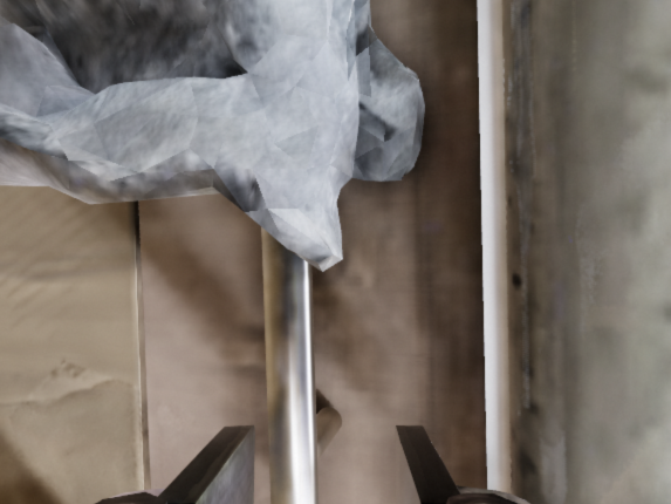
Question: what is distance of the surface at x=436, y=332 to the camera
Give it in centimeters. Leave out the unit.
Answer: 10.5

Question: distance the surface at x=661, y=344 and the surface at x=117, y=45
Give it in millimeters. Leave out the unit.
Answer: 124

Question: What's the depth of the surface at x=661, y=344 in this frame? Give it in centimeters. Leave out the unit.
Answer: 6.0

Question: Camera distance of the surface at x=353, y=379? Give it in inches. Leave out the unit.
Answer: 4.5

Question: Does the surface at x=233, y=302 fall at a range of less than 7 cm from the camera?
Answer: no

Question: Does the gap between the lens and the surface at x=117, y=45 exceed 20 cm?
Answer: no

